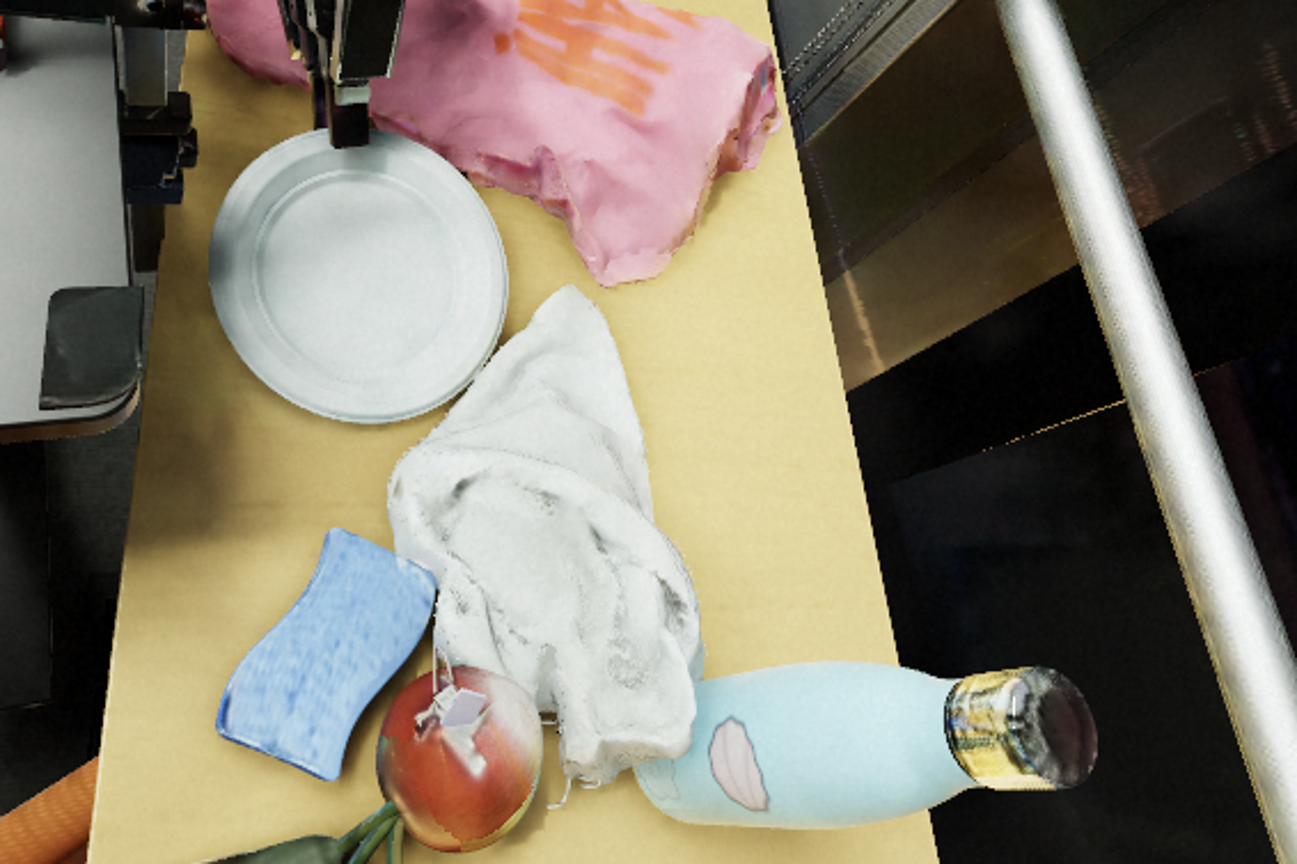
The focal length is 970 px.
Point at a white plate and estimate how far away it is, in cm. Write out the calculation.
Pixel: (321, 234)
Edges: (250, 165), (467, 382)
Size in pixels = √((467 − 250)² + (382 − 165)²) = 307 px
True size ≈ 17.2 cm
Distance from the camera = focal length × true size ÷ size in pixels = 970 × 17.2 ÷ 307 = 54.3 cm
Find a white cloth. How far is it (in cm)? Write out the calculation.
Pixel: (516, 599)
Edges: (481, 371), (615, 778)
Size in pixels = √((615 − 481)² + (778 − 371)²) = 428 px
True size ≈ 22.9 cm
Distance from the camera = focal length × true size ÷ size in pixels = 970 × 22.9 ÷ 428 = 51.9 cm
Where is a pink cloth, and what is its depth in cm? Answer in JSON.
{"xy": [702, 92], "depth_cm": 67.9}
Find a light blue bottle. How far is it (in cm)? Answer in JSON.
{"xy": [853, 716], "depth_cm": 37.5}
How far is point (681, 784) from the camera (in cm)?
47.2
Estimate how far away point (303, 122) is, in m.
0.613
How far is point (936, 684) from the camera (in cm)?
36.1
